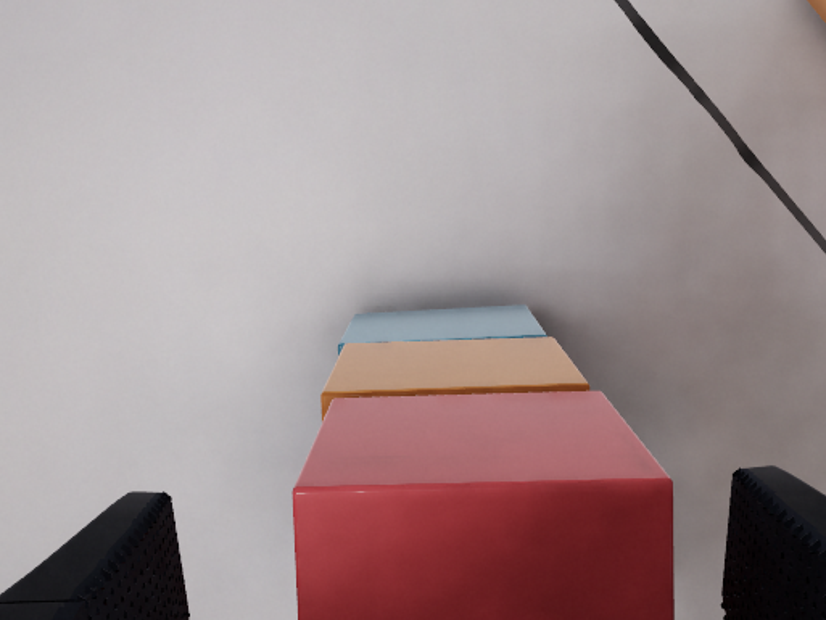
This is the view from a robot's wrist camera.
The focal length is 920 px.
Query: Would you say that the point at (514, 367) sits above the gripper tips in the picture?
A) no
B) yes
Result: B)
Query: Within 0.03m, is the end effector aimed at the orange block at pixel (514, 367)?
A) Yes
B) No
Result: A)
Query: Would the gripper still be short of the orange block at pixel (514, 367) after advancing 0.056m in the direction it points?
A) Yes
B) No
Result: B)
